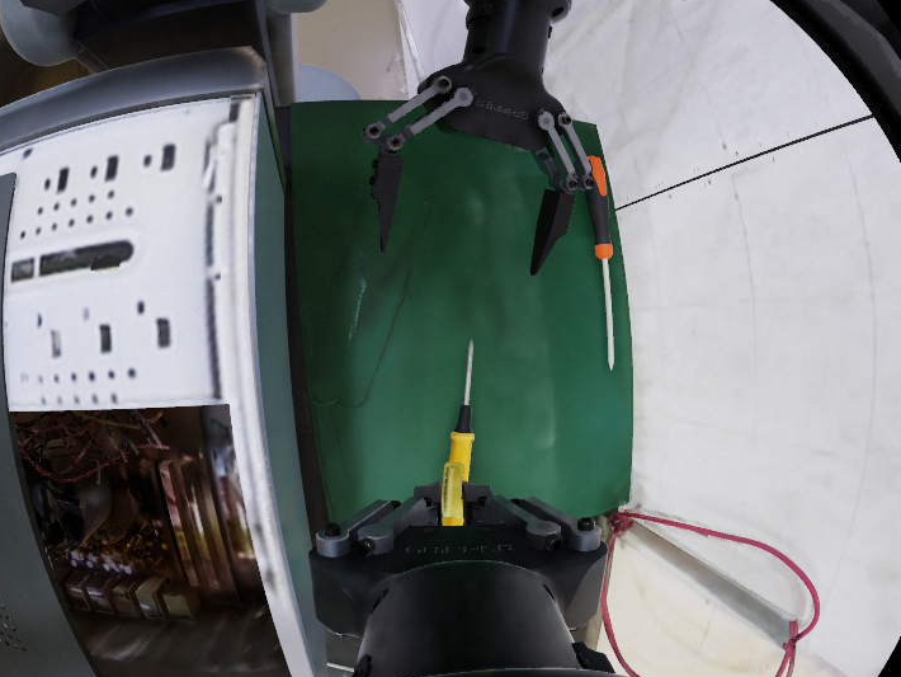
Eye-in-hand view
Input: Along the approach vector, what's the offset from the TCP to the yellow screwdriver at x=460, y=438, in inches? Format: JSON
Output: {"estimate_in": 3.9}
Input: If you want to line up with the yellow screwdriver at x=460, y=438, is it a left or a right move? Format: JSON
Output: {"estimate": "right"}
